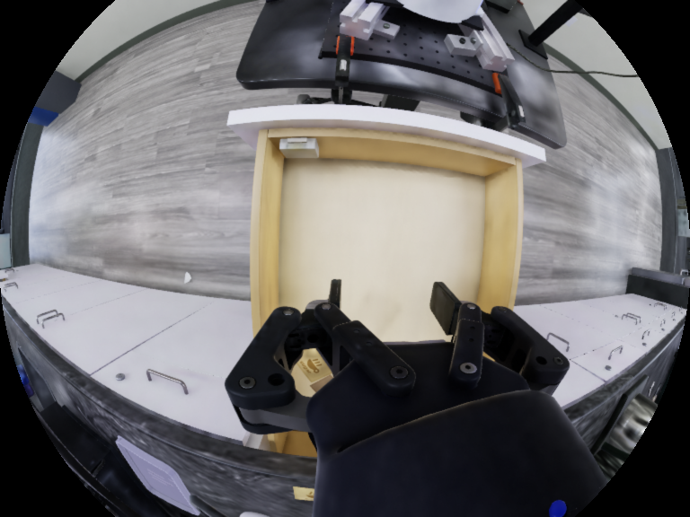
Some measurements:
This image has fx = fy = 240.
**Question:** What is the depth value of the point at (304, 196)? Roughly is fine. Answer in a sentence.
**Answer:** The z-distance from the camera to the point at (304, 196) is 32 centimetres.

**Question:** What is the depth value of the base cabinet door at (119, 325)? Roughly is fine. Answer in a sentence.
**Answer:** The z-distance from the camera to the base cabinet door at (119, 325) is 50 centimetres.

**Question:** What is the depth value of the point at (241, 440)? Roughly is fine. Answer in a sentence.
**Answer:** The z-distance from the camera to the point at (241, 440) is 26 centimetres.

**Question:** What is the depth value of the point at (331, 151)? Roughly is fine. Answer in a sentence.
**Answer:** The z-distance from the camera to the point at (331, 151) is 28 centimetres.

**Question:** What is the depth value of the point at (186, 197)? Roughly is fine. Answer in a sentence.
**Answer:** The z-distance from the camera to the point at (186, 197) is 101 centimetres.

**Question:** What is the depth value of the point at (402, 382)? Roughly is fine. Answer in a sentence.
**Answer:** The z-distance from the camera to the point at (402, 382) is 6 centimetres.

